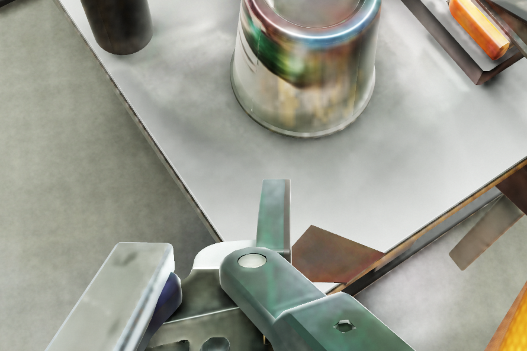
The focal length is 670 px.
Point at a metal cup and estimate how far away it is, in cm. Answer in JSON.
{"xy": [327, 45], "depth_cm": 24.6}
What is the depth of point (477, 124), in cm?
31.0
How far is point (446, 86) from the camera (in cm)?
31.6
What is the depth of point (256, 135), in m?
0.301
